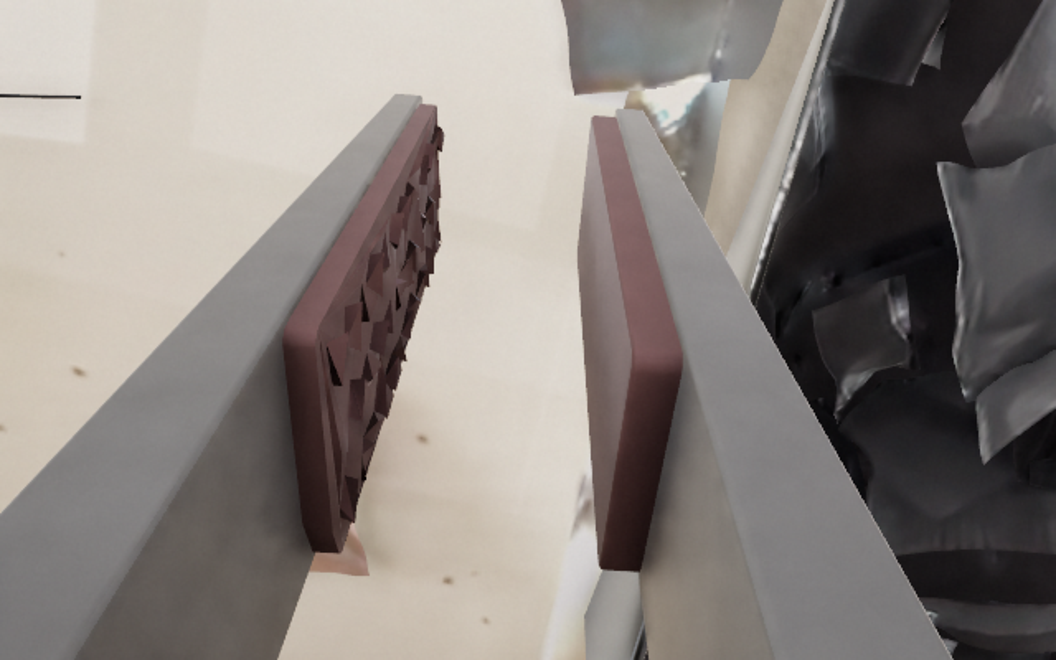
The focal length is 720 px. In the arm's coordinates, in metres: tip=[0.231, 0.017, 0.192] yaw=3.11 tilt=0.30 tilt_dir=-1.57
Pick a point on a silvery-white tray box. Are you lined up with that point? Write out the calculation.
Silvery-white tray box: at (769, 207)
Going straight down, the gripper lands at: (529, 163)
Offset right in the image ≈ 0.059 m
Offset up in the image ≈ -0.005 m
Image right, in the arm's axes = (cos(yaw), sin(yaw)) = (cos(3.11), sin(3.11)) = (-1.000, 0.032)
Image up, in the arm's axes = (-sin(yaw), cos(yaw)) = (-0.032, -1.000)
Move = offset right * image right + offset up * image up = 0.059 * (-1.000, 0.032) + (-0.005) * (-0.032, -1.000) = (-0.059, 0.007) m
New position = tip + move = (0.231, 0.017) + (-0.059, 0.007) = (0.172, 0.024) m
Length of the move = sqrt((-0.059)^2 + 0.007^2) = 0.059 m
Lined up (within 0.02 m)? 0.059 >= 0.02, so no
